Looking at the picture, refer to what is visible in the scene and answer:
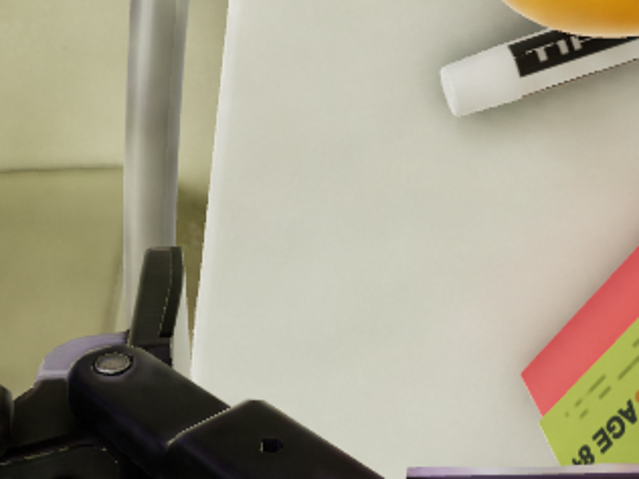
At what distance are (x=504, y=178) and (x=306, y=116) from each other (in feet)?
0.224

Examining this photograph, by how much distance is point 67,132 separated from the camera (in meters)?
1.158

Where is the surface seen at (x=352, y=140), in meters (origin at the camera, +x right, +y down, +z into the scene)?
(0.010, -0.032, 0.291)

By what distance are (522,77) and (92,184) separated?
0.916 metres

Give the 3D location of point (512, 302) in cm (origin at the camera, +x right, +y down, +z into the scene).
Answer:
(6.6, 2.2, 32.2)

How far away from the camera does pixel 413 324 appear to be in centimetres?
32.3

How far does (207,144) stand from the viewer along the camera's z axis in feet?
3.882

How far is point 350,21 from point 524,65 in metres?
0.052

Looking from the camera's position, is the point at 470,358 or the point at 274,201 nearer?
the point at 274,201

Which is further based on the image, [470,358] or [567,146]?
[470,358]

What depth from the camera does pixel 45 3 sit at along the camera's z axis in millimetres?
1084

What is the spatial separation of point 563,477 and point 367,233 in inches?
8.13

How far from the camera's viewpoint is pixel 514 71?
269 millimetres

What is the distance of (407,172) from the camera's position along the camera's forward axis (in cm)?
29.8

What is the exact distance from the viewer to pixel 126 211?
381 mm

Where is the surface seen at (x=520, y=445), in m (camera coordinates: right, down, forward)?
(0.074, 0.077, 0.350)

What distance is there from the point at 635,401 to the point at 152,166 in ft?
0.654

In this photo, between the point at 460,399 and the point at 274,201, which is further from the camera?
the point at 460,399

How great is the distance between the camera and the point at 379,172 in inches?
11.70

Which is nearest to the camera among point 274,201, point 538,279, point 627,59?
point 627,59

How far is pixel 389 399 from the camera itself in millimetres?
336

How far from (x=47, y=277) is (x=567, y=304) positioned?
2.141ft

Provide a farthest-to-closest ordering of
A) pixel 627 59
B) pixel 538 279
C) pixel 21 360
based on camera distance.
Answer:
pixel 21 360 → pixel 538 279 → pixel 627 59
